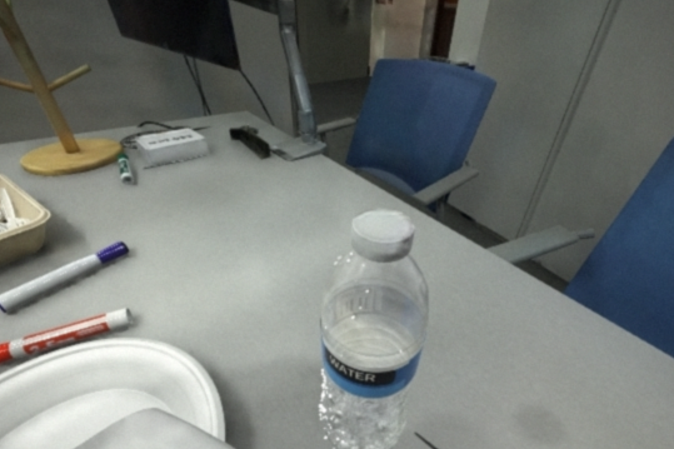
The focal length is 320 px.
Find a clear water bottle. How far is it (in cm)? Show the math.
Location: (369, 389)
Edge pixels: (321, 350), (418, 361)
Size in pixels = √((418 − 321)² + (361 − 350)²) = 98 px
True size ≈ 5.6 cm
Depth = focal length × true size ÷ size in pixels = 320 × 5.6 ÷ 98 = 18.3 cm
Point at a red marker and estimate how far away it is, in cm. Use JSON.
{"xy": [69, 335], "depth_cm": 30.9}
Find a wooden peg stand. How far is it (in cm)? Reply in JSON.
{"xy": [46, 164], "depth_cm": 59.9}
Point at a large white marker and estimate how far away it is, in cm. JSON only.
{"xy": [83, 268], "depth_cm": 38.5}
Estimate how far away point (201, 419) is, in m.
0.244
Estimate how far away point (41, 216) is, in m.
0.400
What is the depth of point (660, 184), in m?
0.540
